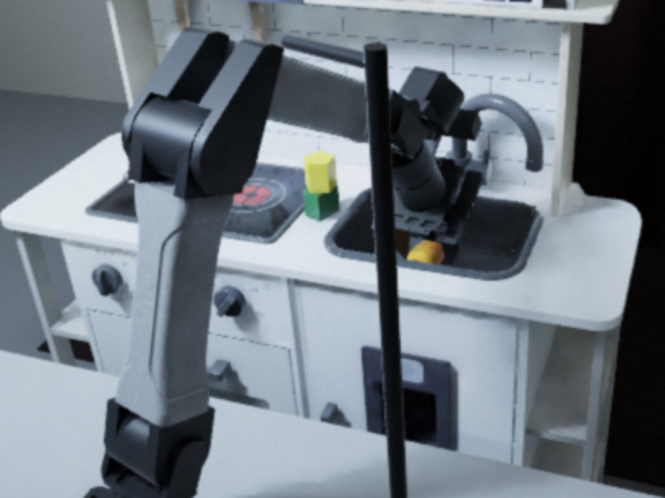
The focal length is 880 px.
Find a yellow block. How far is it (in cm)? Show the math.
Pixel: (323, 167)
Opposite edges: (318, 151), (322, 192)
Apparent span = √((322 - 318)² + (192 - 151)²) = 41 px
Actual span ≈ 5.2 cm
Distance from the camera = focal length × actual span / apparent span = 880 × 5.2 / 41 = 111.6 cm
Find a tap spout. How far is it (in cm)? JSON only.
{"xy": [536, 163], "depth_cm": 105.6}
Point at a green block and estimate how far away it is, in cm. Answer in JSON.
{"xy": [318, 203], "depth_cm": 108.3}
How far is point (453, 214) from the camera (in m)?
1.02
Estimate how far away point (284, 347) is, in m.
1.09
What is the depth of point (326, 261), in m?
1.02
